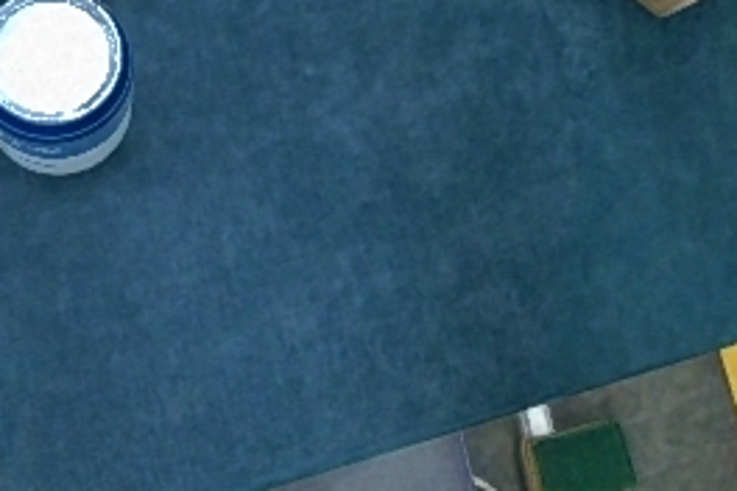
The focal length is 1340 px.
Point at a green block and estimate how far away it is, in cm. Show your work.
Pixel: (562, 456)
Edges: (530, 477), (627, 451)
Span in pixels = sqrt((627 - 530)^2 + (477 - 451)^2) = 100 px
Actual span: about 10.2 cm
Distance = focal length * actual span / span in pixels = 1340 * 10.2 / 100 = 136.7 cm
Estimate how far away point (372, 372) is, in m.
0.631
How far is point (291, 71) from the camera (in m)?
0.655
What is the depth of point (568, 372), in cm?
65.1
